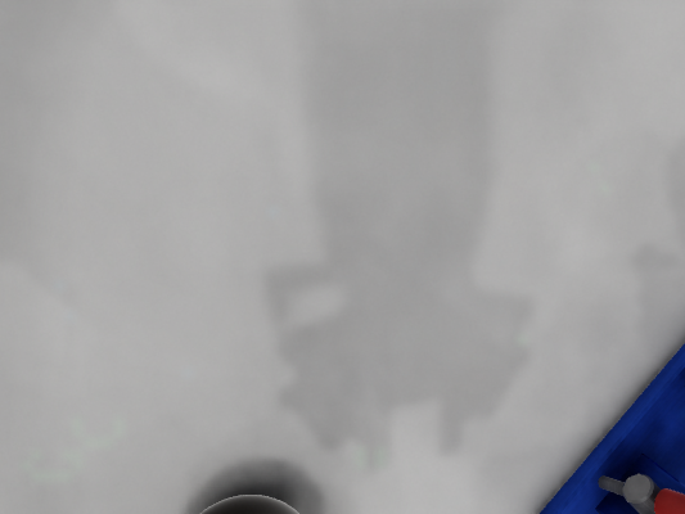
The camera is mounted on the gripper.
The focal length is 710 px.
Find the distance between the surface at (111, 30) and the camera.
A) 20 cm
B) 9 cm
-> A
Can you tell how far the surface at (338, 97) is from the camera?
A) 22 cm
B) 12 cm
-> A
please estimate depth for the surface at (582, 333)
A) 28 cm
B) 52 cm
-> A
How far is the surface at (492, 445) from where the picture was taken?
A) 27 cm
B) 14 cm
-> A
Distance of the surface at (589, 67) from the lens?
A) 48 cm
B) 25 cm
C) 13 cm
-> B
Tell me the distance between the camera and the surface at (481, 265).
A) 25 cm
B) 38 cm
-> A
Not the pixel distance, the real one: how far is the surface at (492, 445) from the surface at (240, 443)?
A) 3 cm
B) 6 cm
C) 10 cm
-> C
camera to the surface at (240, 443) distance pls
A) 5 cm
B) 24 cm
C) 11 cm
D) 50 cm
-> B
